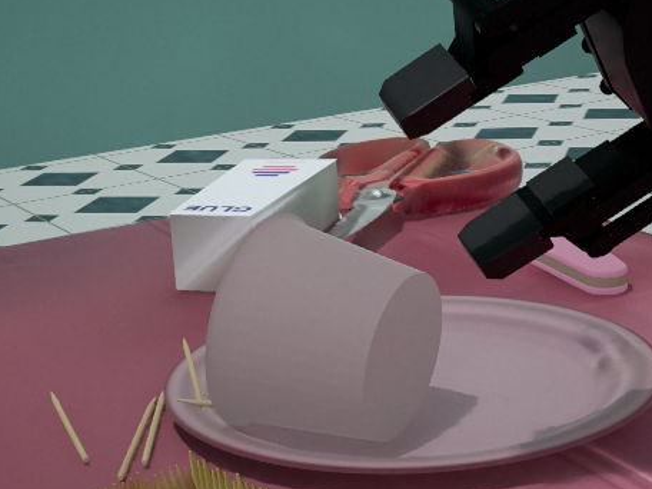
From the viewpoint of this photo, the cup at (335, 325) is 16.6 in away.
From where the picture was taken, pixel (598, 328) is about 20.1 in away.
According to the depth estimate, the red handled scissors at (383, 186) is 27.7 in from the camera.
